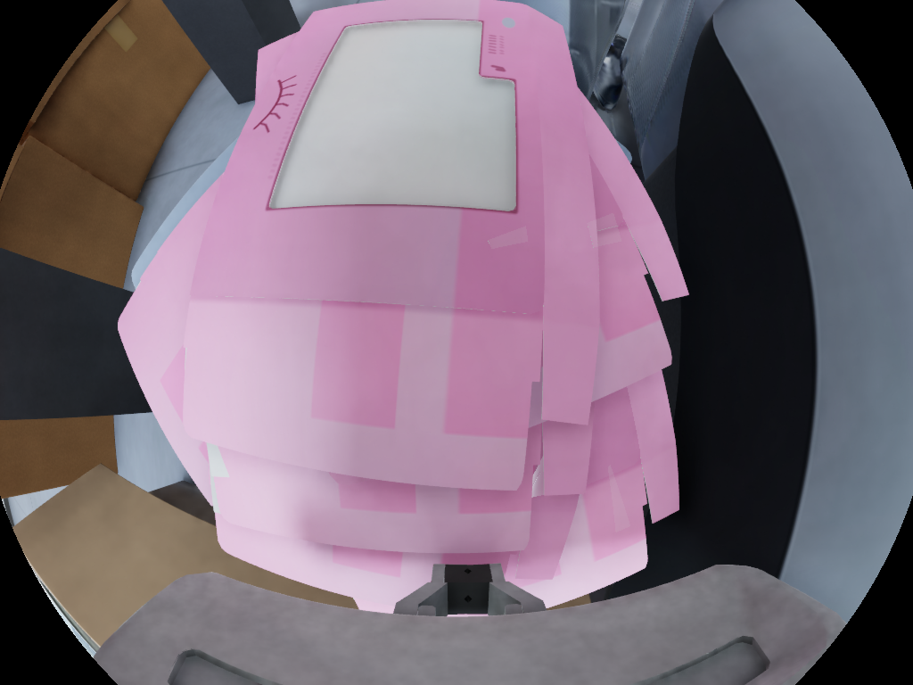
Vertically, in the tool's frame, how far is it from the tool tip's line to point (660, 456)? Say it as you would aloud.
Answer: Forty-seven millimetres up.
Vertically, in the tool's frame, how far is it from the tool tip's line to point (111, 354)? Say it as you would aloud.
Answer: Ninety-nine millimetres up.
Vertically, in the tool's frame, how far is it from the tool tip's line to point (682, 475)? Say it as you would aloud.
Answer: Twenty-nine millimetres up.
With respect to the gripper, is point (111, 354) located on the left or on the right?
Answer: Left.
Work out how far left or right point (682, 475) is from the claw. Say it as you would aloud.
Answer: One hundred twenty-six millimetres right.
